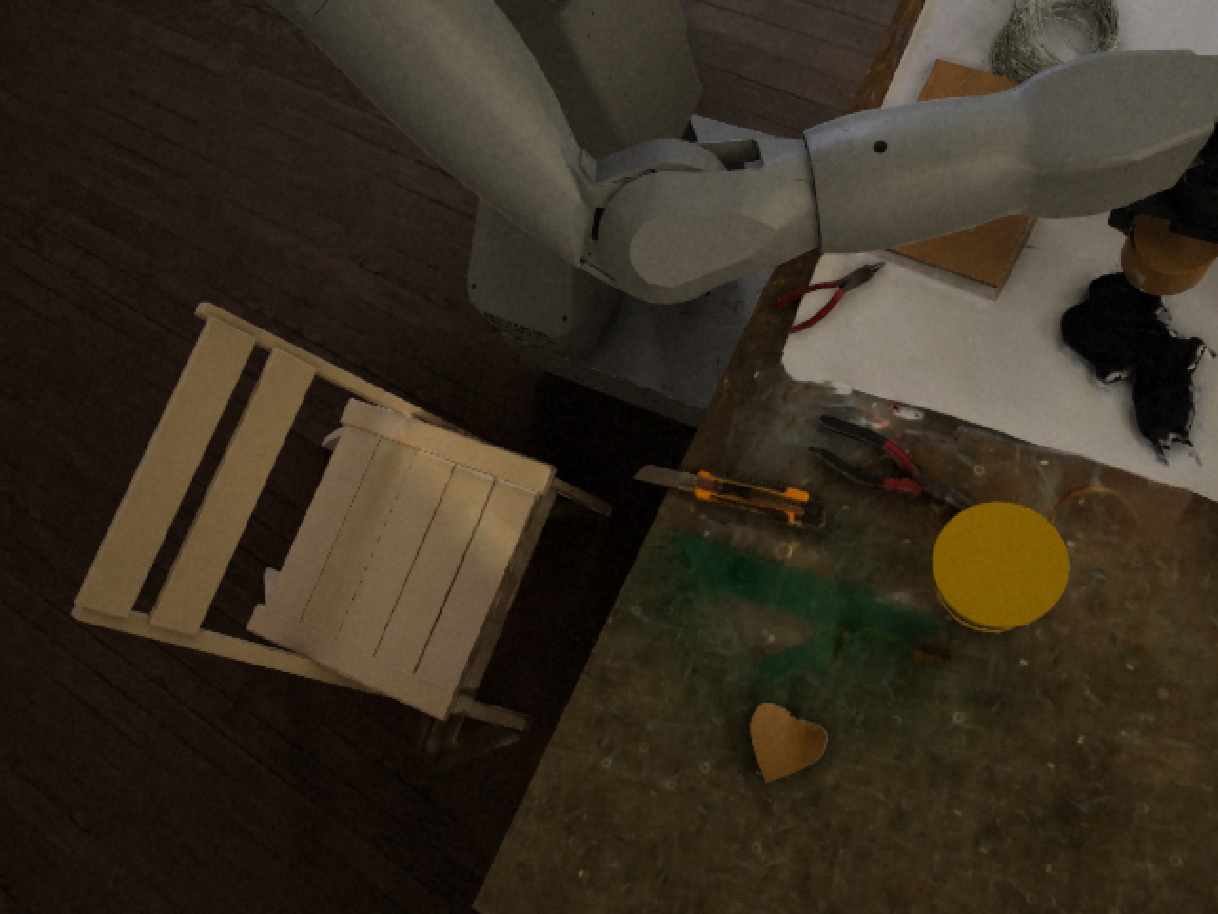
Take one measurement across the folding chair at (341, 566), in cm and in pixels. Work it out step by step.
Physical size ≈ 45.5 cm
Opposite edges: (297, 675), (410, 403)
Size in the image = √((410 − 297)² + (675 − 403)²) = 295 px
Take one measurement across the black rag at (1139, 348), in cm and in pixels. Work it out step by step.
Physical size ≈ 16.4 cm
Opposite edges: (1088, 289), (1194, 413)
Size in the image = √((1194 − 1088)² + (413 − 289)²) = 163 px
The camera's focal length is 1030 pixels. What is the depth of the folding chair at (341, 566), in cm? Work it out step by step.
Depth = focal length × physical size ÷ size in the image = 1030 × 45.5 ÷ 295 = 158.9 cm
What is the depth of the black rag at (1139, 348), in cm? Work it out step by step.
Depth = focal length × physical size ÷ size in the image = 1030 × 16.4 ÷ 163 = 103.6 cm
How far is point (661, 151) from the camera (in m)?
0.787
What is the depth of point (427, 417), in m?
1.662
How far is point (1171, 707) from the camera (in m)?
0.986
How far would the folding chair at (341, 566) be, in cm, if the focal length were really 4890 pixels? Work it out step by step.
Depth = focal length × physical size ÷ size in the image = 4890 × 45.5 ÷ 295 = 754.2 cm
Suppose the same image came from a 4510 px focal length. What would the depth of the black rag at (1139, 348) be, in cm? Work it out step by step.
Depth = focal length × physical size ÷ size in the image = 4510 × 16.4 ÷ 163 = 453.8 cm
